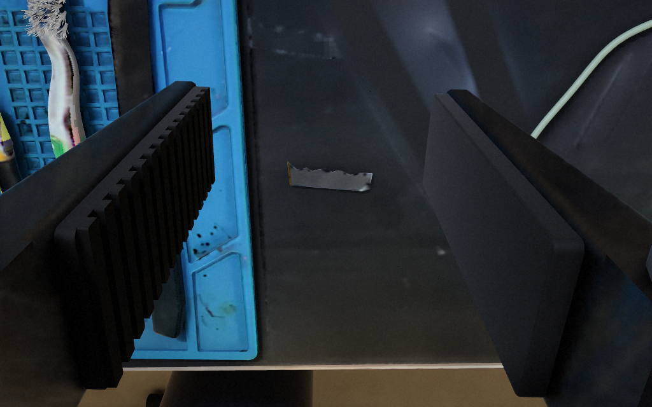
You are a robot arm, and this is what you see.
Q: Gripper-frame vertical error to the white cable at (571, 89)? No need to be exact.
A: 2 cm down
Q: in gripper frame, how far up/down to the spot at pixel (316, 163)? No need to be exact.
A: 6 cm down
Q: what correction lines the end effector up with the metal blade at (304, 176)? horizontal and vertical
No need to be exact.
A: 1 cm to the left, 6 cm down
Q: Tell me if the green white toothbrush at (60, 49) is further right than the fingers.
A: no
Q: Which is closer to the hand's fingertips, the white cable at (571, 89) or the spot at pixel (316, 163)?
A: the spot at pixel (316, 163)
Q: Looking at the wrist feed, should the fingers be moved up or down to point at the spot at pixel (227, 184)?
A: down
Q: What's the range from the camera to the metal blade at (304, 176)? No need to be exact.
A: 26 cm
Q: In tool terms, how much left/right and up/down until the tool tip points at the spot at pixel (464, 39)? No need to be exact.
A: 6 cm to the right, 0 cm up
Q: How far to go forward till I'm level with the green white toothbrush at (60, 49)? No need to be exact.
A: 12 cm
